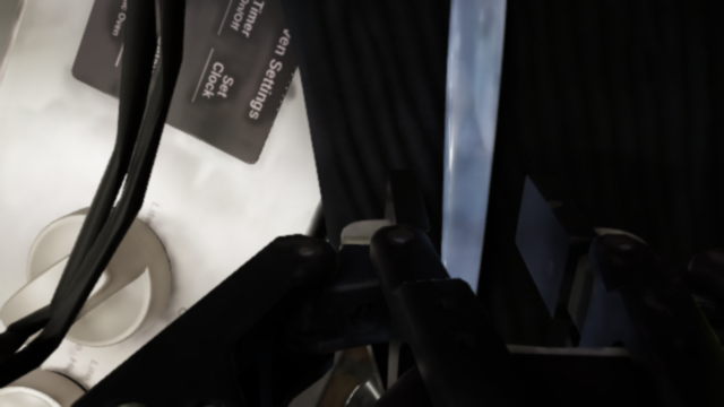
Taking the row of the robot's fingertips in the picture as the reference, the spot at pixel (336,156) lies above it.
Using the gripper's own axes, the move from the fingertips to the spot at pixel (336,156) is 3.6 cm left, 0.4 cm up and 2.6 cm forward.
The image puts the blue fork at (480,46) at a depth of 17.4 cm.
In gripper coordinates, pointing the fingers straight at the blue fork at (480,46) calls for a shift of 0.5 cm right and 3.8 cm up.
